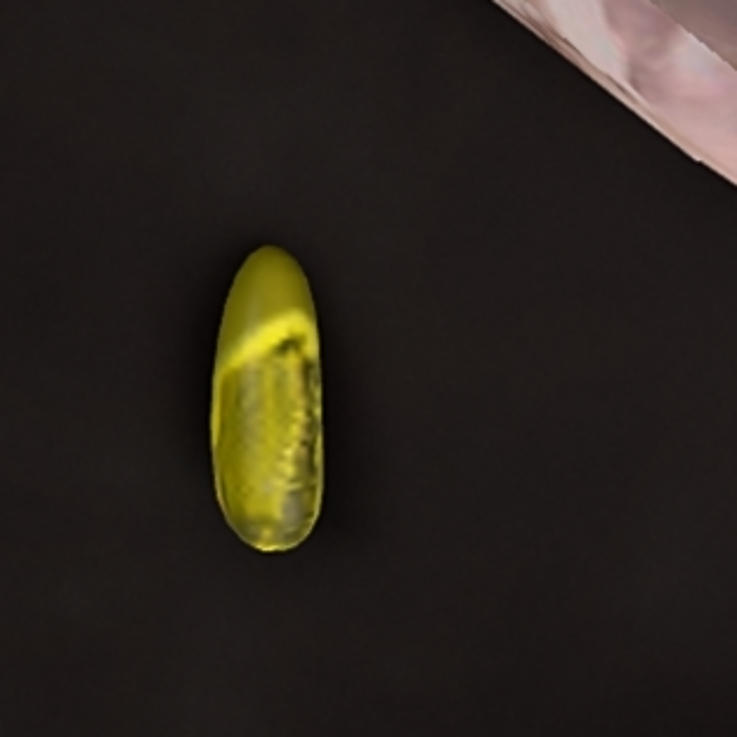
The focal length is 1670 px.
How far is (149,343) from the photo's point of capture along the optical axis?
7.12 inches

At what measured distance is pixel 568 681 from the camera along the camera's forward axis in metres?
0.19

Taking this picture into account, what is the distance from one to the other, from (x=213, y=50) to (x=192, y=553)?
2.19 inches

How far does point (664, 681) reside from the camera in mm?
191

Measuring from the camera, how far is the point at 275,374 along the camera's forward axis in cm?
17.1

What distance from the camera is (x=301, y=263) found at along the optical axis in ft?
0.58

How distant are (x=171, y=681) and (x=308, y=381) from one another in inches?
1.76

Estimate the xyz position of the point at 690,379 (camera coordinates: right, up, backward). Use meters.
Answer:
(0.035, -0.001, -0.178)

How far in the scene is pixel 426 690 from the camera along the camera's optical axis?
0.19 metres

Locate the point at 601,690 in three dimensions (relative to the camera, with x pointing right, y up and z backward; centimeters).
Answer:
(2.7, -3.8, -19.2)

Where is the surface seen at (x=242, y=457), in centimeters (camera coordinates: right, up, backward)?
(-1.3, -0.9, -17.2)

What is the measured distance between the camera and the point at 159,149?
174 millimetres

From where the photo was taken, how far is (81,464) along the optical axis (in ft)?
0.61

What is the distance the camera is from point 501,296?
176 mm
